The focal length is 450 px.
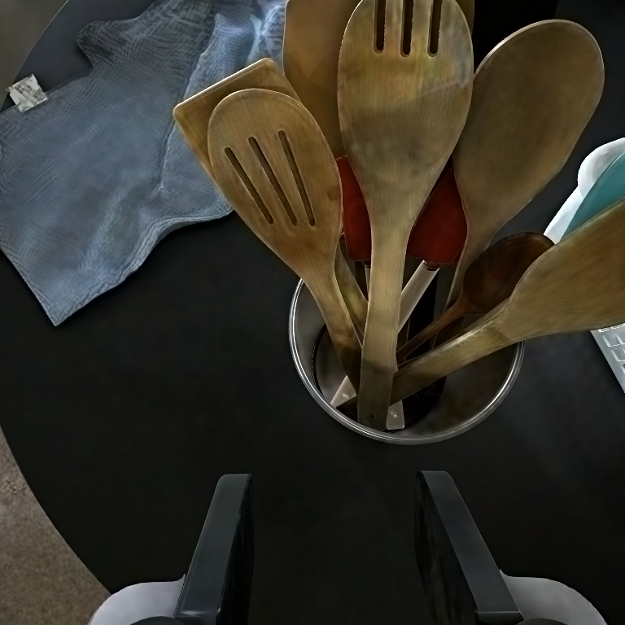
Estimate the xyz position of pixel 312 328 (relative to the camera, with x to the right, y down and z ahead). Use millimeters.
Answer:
(0, 14, 384)

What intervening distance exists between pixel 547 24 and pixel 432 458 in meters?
0.337

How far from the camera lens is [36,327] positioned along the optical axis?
45.5 cm

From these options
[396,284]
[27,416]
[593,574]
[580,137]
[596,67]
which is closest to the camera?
[596,67]

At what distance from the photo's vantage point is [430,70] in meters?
0.191

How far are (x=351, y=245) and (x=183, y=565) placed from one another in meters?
0.313

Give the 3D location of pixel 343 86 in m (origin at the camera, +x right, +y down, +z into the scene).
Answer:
(0.014, -0.103, 0.205)

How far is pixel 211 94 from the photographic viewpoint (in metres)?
0.200

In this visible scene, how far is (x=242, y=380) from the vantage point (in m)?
0.431

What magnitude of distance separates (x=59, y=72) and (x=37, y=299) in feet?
0.955

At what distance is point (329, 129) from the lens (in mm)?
247

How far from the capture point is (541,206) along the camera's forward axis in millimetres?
470

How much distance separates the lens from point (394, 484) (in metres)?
0.400

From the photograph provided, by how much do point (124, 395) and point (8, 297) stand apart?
16.6cm

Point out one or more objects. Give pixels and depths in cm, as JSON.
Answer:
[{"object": "wooden spoon", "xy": [281, 230], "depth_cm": 24.5}, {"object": "wooden spatula", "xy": [573, 273], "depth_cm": 21.6}, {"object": "wooden fork", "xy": [413, 112], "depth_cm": 20.5}]

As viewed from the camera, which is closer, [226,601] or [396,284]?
[226,601]

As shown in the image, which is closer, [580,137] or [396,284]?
[396,284]

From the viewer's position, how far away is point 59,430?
0.425 metres
